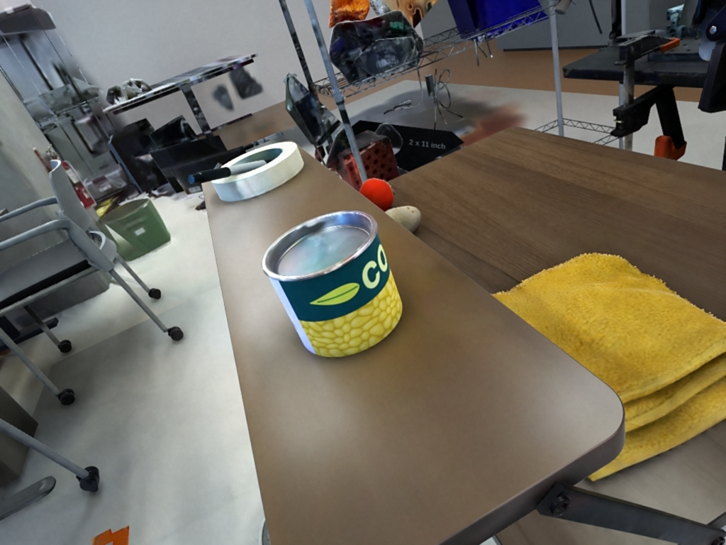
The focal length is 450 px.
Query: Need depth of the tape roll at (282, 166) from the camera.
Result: That's 20.5 inches.
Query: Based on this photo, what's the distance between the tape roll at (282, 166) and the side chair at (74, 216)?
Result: That's roughly 59.8 inches.
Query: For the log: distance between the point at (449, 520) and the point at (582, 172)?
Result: Around 22.2 inches, point to point.
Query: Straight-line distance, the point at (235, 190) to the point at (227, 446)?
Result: Somewhere around 42.4 inches.
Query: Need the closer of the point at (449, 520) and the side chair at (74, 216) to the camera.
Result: The point at (449, 520) is the nearer one.
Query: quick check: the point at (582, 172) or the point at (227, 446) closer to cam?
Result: The point at (582, 172).
